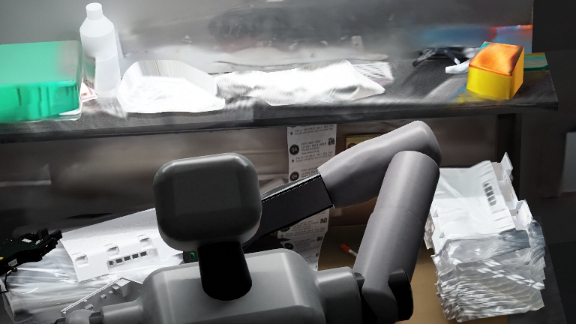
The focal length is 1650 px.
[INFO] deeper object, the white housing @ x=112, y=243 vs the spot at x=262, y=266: white housing @ x=112, y=243
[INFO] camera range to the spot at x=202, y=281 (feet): 7.9
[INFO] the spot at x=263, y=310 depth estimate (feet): 7.7
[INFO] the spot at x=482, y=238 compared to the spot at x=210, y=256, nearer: spot at x=210, y=256
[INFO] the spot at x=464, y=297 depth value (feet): 10.0
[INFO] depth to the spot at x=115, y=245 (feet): 10.1
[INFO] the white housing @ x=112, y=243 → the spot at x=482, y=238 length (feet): 2.3
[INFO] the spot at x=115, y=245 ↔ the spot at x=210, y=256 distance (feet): 2.5
